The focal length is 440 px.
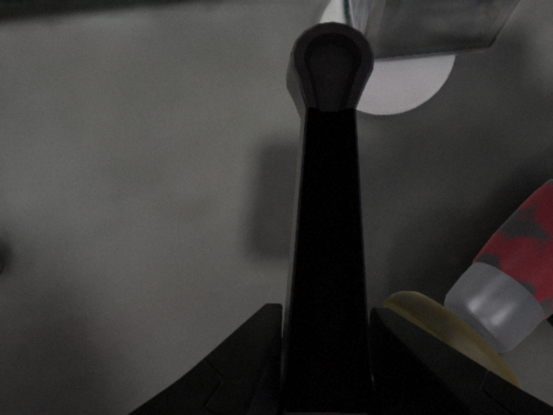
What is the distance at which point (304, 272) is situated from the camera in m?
0.099

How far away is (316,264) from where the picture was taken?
10.2cm

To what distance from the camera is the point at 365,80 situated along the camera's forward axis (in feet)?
0.328

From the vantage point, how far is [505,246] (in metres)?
0.201

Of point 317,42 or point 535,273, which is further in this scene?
point 535,273

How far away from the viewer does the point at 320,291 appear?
102mm

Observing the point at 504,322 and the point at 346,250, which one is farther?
the point at 504,322

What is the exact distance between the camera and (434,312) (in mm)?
181

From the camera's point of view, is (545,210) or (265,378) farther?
(545,210)

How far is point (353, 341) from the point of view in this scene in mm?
99

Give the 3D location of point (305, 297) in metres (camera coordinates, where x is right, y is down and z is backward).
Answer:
(0.007, 0.020, -0.100)

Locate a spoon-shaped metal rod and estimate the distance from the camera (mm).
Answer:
(327, 339), 101 mm

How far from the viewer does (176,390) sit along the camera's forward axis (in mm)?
63

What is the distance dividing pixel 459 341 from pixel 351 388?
9.0 cm

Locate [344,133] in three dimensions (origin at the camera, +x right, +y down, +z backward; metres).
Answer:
(0.016, -0.017, -0.102)

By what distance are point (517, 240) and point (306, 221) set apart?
0.468ft

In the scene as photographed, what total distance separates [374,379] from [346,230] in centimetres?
3.4
